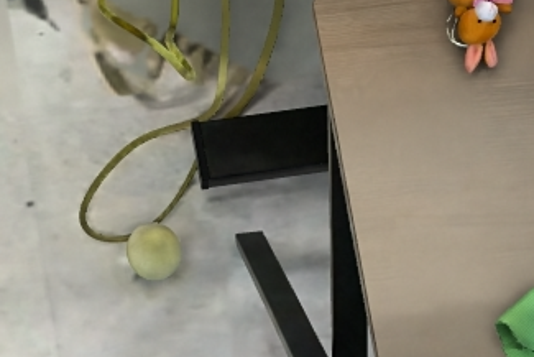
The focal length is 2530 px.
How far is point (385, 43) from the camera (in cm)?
208.1
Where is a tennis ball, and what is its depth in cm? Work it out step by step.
Location: (158, 254)
Edges: (154, 222), (154, 279)
Size in the image = 279 - 222 = 57 px
Actual size ≈ 6.1 cm
Depth = focal length · actual size / size in the image = 2530 · 6.1 / 57 = 270.8 cm
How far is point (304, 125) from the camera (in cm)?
275.7
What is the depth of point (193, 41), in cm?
288.4
